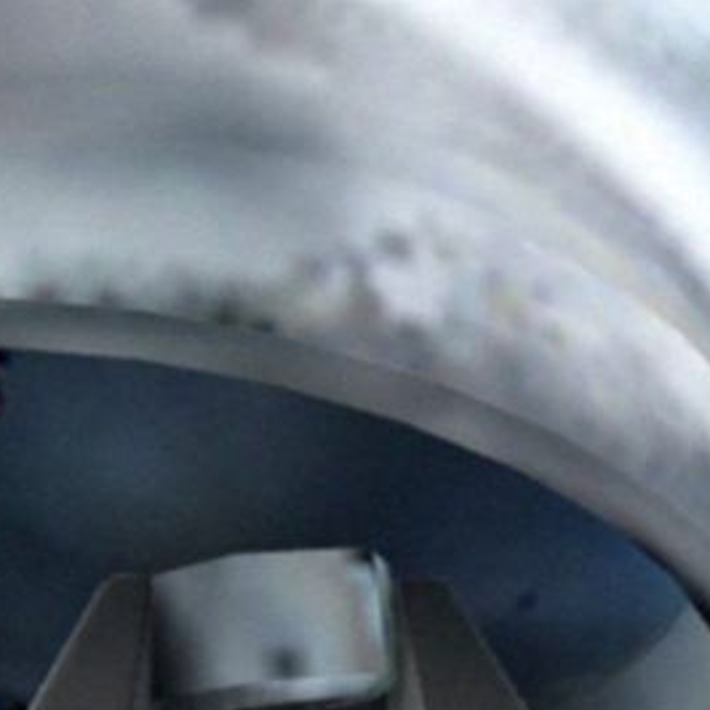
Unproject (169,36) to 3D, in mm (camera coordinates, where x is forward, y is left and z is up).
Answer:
(67, 9, 15)

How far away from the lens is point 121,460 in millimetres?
143

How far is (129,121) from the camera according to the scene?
0.066m

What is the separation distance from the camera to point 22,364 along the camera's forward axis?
0.465 feet

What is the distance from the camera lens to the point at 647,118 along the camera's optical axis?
0.070m

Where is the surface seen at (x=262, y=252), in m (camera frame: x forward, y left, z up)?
(0.059, 0.004, 0.004)

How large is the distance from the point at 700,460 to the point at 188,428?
0.090 m

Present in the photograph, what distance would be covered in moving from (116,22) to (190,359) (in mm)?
18

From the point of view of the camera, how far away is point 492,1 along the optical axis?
0.067 m

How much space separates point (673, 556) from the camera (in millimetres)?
66

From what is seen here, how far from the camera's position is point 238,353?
5.8 centimetres

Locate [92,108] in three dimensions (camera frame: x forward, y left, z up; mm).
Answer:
(66, 12, 11)

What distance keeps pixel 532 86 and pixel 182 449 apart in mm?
85

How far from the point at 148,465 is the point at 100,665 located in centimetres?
6.1

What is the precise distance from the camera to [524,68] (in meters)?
0.068

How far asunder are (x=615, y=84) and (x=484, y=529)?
0.236 feet

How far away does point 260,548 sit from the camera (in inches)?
5.52
